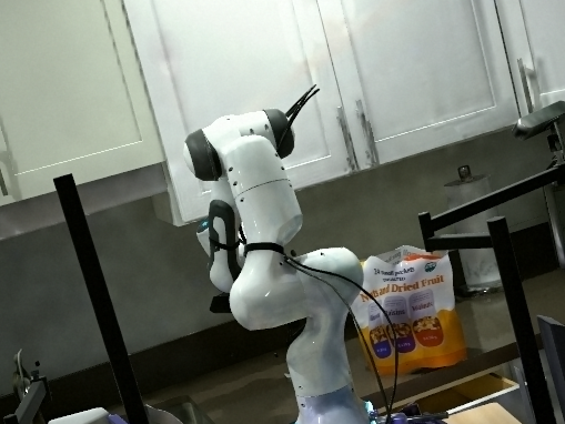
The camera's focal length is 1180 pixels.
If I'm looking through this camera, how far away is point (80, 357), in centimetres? Approx. 305cm.
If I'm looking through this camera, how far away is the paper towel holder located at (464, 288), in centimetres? Approx. 321cm.
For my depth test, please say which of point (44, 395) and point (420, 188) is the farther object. Point (420, 188).
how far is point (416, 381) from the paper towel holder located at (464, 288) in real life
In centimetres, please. Approx. 63cm.
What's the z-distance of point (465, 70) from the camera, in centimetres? Approx. 295cm.
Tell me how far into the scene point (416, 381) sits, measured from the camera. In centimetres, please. Approx. 263cm.
